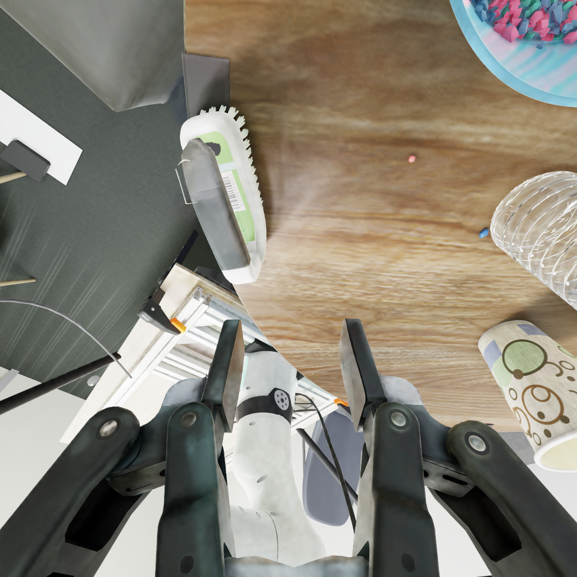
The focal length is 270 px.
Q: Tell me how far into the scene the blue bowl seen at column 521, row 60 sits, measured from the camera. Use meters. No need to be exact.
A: The blue bowl seen at column 521, row 60 sits about 0.13m away.
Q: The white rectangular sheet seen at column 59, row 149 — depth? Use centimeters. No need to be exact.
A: The depth is 113cm.
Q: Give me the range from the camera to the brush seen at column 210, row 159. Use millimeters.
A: 134mm or so.
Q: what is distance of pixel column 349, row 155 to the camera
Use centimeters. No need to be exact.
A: The camera is 19cm from pixel column 349, row 155.
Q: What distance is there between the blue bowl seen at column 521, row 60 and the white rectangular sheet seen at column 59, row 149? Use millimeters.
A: Around 1528mm, point to point.
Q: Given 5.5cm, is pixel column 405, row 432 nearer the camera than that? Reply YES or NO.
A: NO
